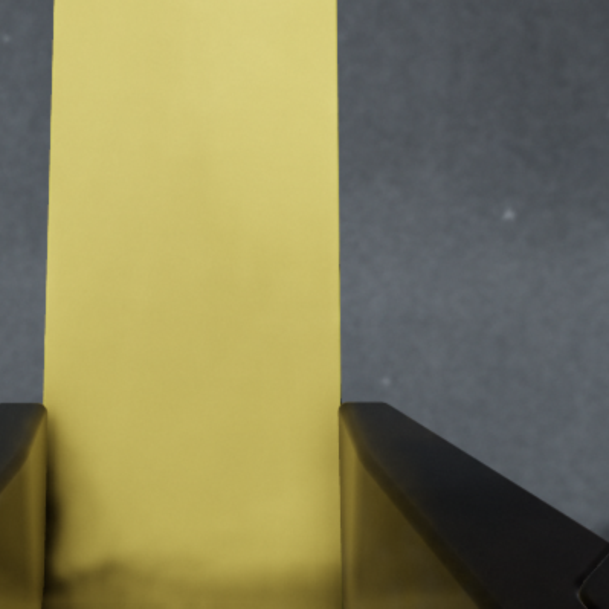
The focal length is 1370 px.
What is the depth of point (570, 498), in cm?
21.7
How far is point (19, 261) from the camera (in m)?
0.23
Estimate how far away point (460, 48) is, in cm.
22.3
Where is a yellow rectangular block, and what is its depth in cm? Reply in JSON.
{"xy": [179, 396], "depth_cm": 11.3}
